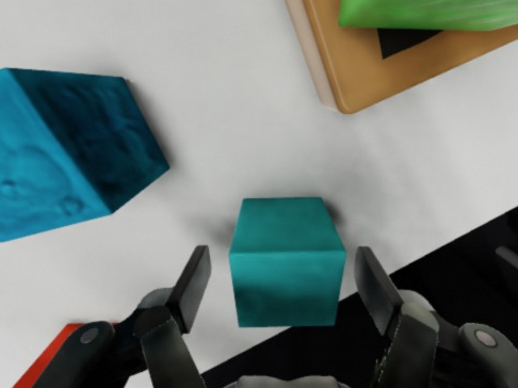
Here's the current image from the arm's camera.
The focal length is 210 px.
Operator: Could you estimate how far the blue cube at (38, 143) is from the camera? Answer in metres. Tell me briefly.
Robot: From the viewpoint of this photo, the blue cube at (38, 143) is 0.070m away.
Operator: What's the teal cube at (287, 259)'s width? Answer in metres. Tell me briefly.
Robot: In reality, the teal cube at (287, 259) is 0.053m wide.
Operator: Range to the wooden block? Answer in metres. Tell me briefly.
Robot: Measured from the camera, the wooden block is 0.079m away.
